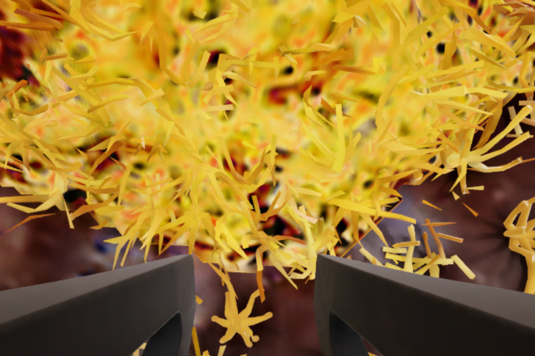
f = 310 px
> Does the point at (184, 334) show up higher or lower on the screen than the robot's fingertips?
In the camera image, the point at (184, 334) appears lower than the robot's fingertips.
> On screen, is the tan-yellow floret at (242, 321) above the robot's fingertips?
No.
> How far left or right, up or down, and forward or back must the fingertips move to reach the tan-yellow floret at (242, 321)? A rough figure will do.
To get to the tan-yellow floret at (242, 321): 0 cm to the left, 2 cm down and 1 cm forward.
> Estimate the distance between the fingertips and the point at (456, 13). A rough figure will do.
10 cm away.
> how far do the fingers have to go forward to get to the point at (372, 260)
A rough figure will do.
The point at (372, 260) is 3 cm ahead.
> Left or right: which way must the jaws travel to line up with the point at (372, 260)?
For the point at (372, 260), it's right.
